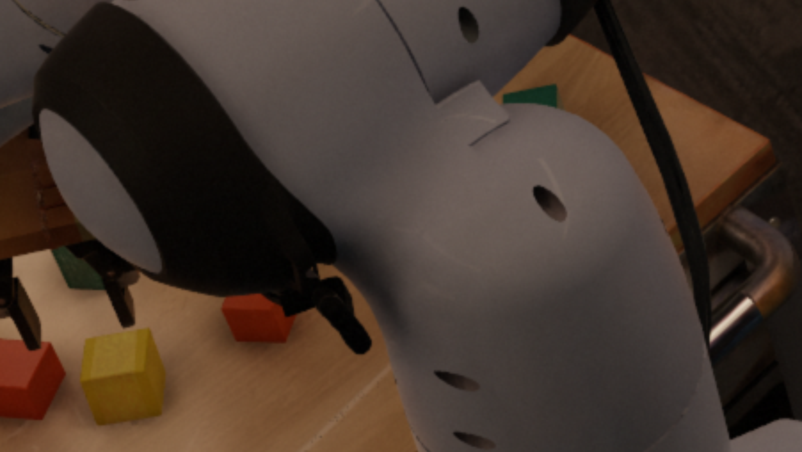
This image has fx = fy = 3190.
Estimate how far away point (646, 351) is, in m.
1.077
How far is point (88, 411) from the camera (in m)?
1.810
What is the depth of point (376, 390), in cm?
176.0
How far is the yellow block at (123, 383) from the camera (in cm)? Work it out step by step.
True size ≈ 5.0 cm
Endpoints: (115, 333), (130, 421)
Apparent size = sqrt((130 - 115)^2 + (421 - 333)^2) = 89 px
Distance from the camera = focal length * true size / apparent size = 3190 * 5.0 / 89 = 179.2 cm
